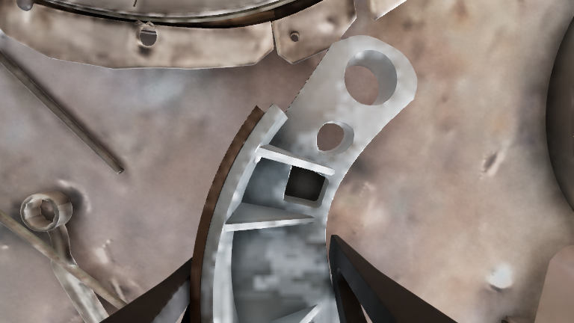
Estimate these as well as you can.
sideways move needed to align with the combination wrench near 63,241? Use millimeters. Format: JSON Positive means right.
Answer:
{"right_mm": -144}
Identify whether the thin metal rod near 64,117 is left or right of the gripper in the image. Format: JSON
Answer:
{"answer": "left"}
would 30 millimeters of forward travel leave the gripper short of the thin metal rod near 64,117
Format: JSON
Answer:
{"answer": true}
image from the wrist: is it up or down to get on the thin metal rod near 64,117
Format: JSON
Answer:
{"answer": "up"}
